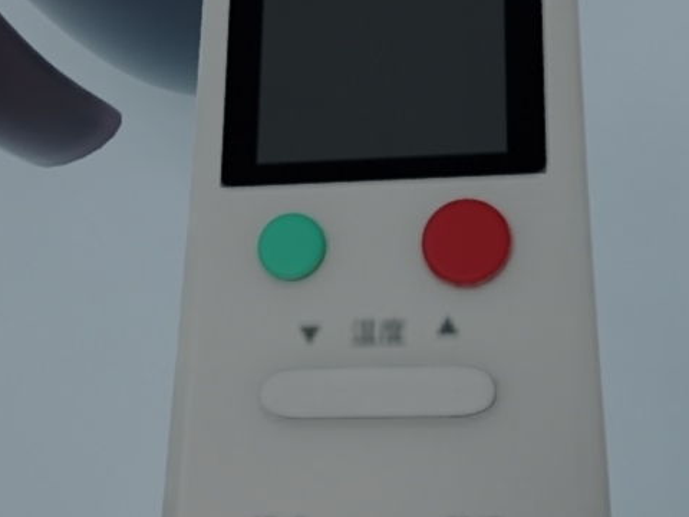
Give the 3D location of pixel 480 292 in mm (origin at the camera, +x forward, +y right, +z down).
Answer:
(107, 12, 3)

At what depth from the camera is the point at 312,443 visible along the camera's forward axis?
0.107 meters

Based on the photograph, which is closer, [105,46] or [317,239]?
[317,239]

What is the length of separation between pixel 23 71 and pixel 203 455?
0.561 ft

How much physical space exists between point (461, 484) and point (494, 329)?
0.045ft

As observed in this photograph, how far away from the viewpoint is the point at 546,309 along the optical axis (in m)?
0.105

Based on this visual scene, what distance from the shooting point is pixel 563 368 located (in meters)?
0.104

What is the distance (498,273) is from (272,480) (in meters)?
0.027

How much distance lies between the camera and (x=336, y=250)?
0.363 ft

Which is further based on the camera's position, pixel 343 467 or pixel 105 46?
pixel 105 46

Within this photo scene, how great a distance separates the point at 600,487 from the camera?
101 mm

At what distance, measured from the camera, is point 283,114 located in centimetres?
11.5

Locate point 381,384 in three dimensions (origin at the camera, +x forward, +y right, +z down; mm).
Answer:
(105, 3, 11)

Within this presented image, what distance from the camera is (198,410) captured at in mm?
110

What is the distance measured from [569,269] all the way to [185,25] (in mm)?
232

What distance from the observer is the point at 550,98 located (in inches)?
4.32
